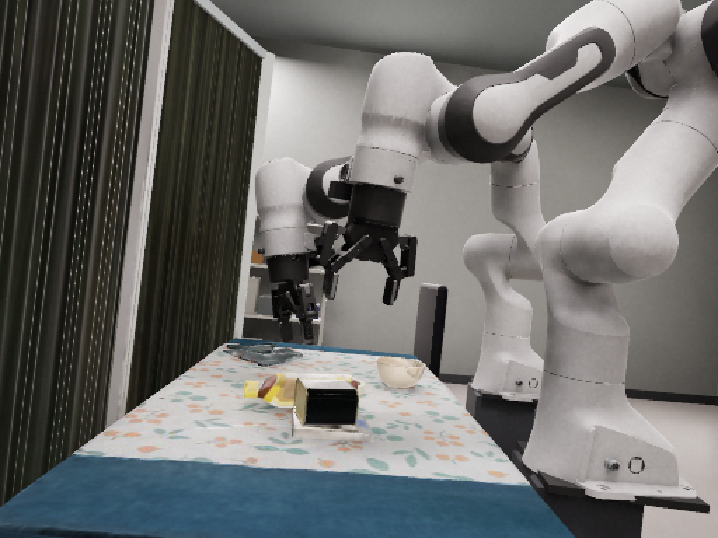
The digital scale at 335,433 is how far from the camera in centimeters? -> Roughly 76.0 centimeters.
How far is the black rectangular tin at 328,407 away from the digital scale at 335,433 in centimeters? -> 4.2 centimeters
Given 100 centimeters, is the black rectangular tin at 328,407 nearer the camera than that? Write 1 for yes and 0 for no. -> 1
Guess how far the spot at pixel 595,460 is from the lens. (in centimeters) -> The depth is 66.4 centimeters.
